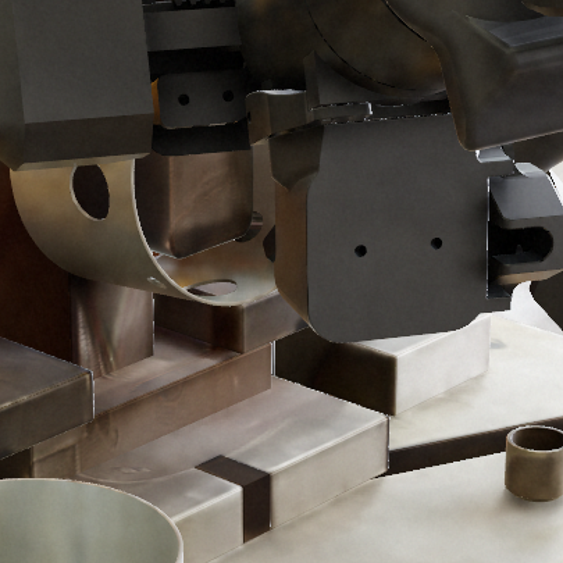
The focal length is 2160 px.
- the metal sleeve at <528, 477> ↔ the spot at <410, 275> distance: 335 millimetres
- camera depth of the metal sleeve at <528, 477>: 865 millimetres
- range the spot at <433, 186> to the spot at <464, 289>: 29 millimetres
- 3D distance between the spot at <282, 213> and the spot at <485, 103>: 115 millimetres
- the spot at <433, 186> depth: 542 millimetres
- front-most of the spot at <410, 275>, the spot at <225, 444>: the spot at <410, 275>
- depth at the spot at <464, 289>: 552 millimetres
